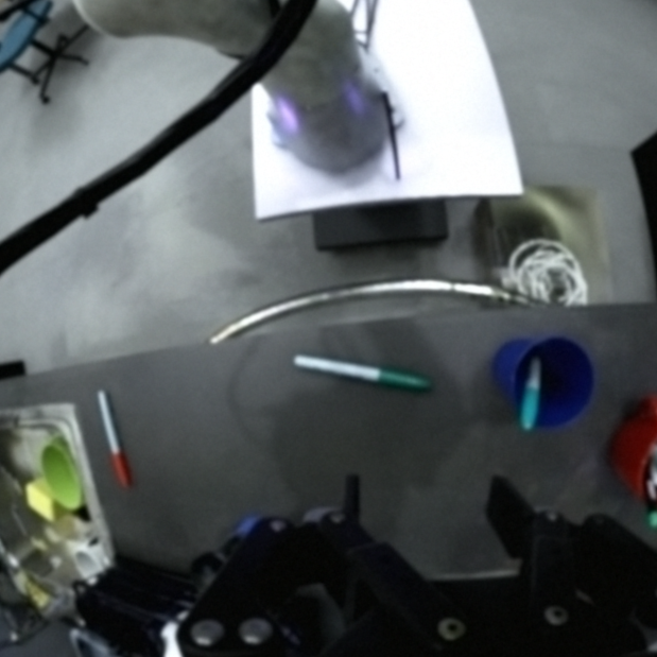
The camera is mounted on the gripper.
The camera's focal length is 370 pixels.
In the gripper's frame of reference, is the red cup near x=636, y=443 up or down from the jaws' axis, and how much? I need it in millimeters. down by 39
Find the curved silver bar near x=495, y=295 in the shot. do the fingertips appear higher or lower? lower
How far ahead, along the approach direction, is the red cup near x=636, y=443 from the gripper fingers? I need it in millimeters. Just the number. 139
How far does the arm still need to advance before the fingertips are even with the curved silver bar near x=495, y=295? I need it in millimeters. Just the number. 313
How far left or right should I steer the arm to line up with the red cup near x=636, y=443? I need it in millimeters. right by 262
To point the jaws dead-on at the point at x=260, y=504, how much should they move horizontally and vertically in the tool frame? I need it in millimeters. left by 149; down by 152
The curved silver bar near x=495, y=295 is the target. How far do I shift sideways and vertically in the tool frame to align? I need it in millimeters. right by 149; up by 106
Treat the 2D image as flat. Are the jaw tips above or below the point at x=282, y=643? above
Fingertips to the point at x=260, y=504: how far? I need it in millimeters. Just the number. 326
